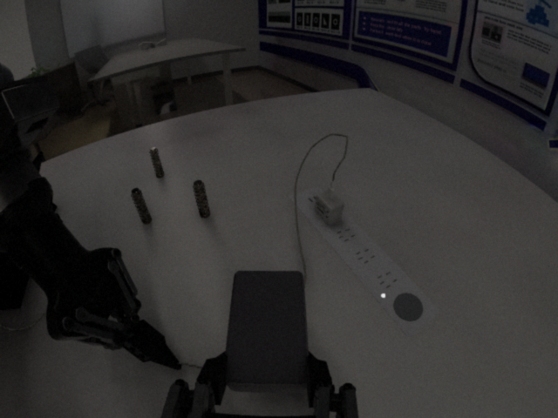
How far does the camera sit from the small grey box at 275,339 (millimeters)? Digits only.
177
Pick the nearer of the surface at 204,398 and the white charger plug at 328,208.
surface at 204,398
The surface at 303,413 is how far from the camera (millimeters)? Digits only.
189
